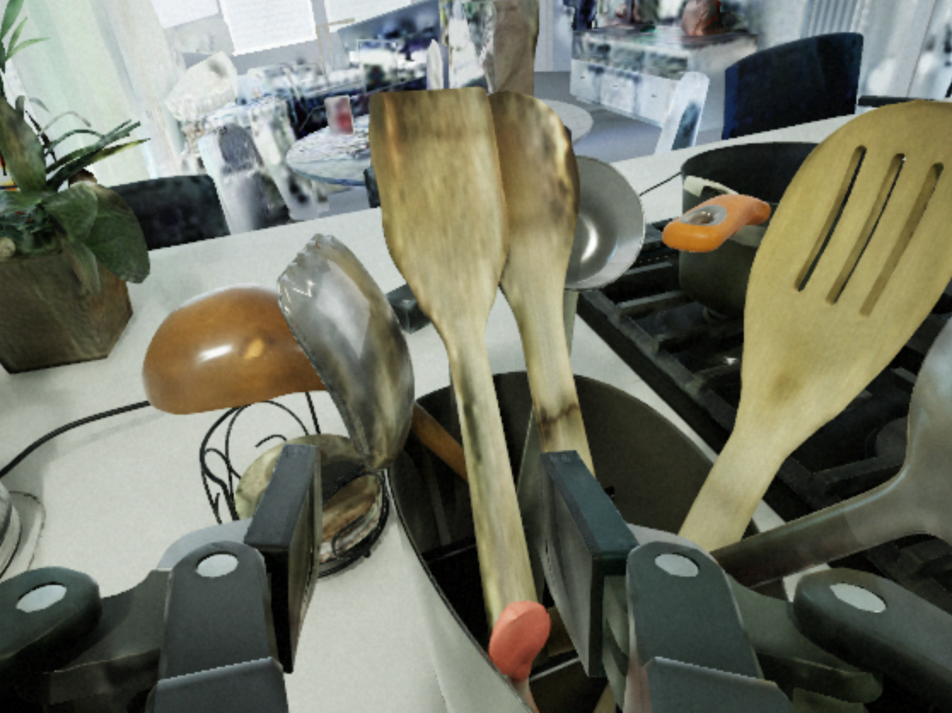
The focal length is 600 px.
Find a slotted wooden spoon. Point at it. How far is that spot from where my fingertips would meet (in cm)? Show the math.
Where the fingertips would meet: pixel (427, 486), depth ≈ 12.4 cm
Slotted wooden spoon: pixel (807, 342), depth ≈ 19.7 cm
Ahead = object depth - fingertip depth = 19.7 - 12.4 = 7.3 cm
Right of the fingertips ≈ 12.9 cm
Down from the fingertips ≈ -3.0 cm
Distance = √(ahead² + right² + down²) = √(7.3² + 12.9² + (-3.0)²) = 15.1 cm
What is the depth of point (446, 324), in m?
0.267
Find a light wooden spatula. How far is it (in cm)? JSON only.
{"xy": [435, 217], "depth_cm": 26.7}
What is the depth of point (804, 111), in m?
1.449
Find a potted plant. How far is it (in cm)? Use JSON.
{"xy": [46, 307], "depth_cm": 62.5}
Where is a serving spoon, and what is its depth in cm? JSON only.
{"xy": [365, 401], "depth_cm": 22.3}
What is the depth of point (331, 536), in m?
0.376
